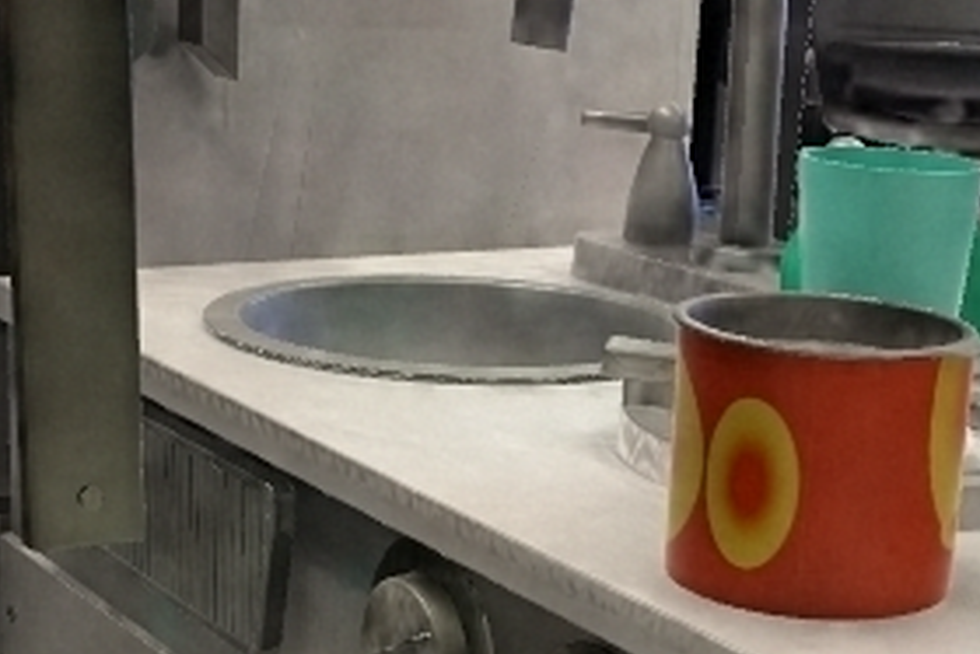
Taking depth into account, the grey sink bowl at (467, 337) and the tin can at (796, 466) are 359 millimetres apart.
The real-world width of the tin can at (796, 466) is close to 62 millimetres.
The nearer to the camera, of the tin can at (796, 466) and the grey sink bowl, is the tin can.
